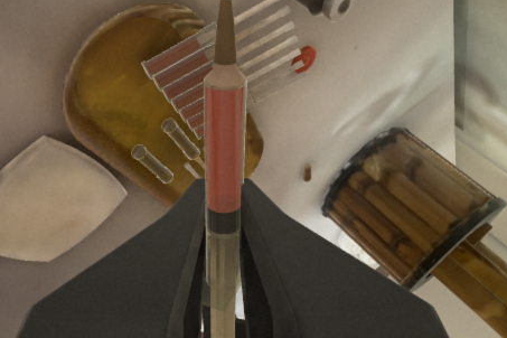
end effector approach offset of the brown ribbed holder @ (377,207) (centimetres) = 29.0
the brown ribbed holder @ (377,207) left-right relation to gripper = right
